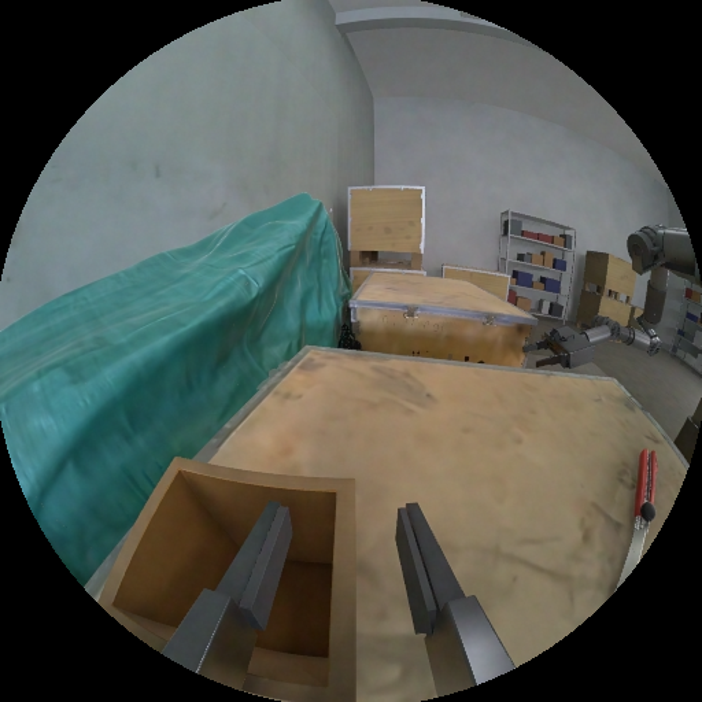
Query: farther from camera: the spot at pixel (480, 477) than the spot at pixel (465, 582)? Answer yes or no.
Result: yes
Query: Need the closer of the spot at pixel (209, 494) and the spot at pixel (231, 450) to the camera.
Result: spot at pixel (209, 494)
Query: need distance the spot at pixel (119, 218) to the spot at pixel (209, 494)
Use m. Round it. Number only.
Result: 0.79
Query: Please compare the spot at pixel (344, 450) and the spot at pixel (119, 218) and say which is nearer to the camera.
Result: spot at pixel (344, 450)
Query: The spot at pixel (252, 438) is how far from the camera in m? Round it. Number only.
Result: 0.23
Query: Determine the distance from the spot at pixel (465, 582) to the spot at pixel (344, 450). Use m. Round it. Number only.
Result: 0.16
